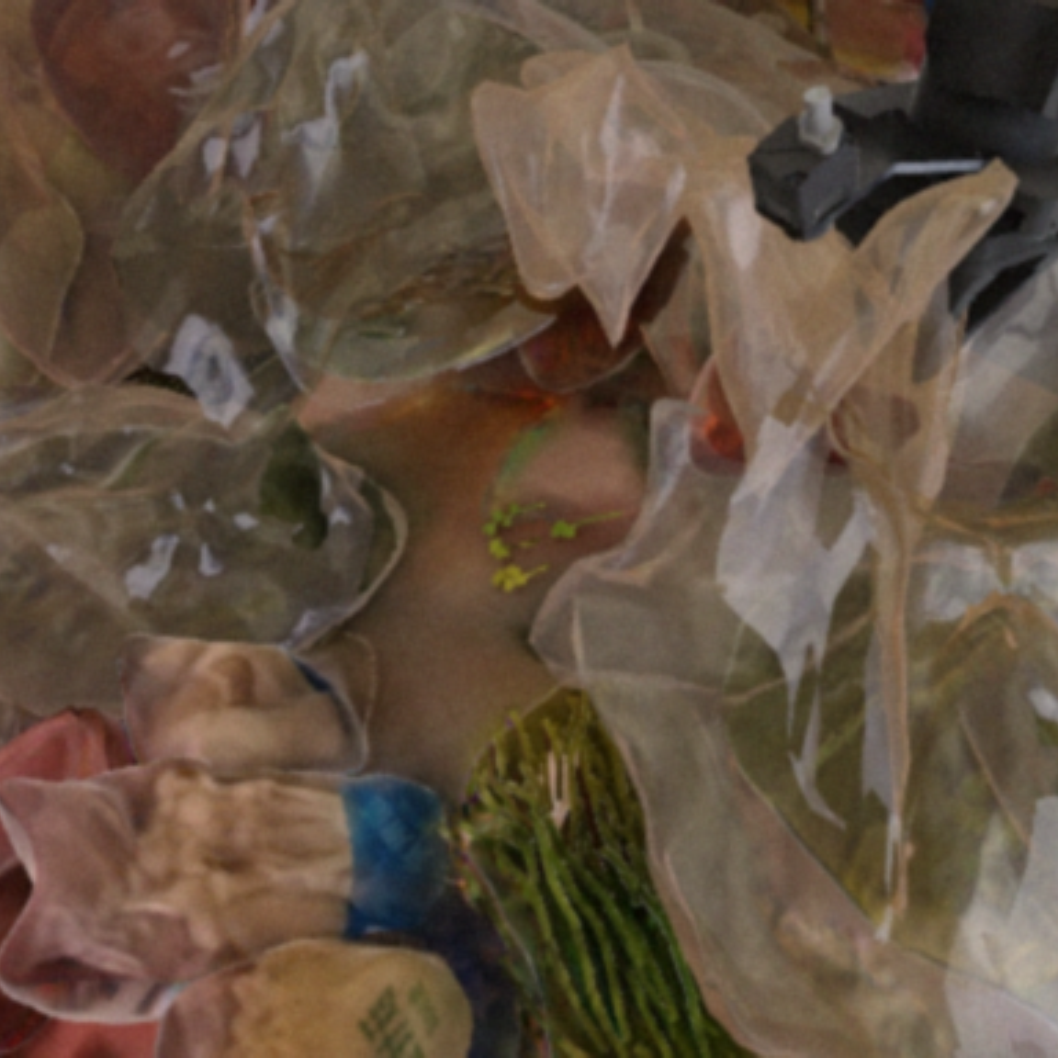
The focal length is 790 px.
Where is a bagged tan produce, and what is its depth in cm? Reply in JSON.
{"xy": [161, 896], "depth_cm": 35.1}
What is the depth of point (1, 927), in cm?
47.0
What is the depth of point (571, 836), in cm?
43.4
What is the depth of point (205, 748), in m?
0.422
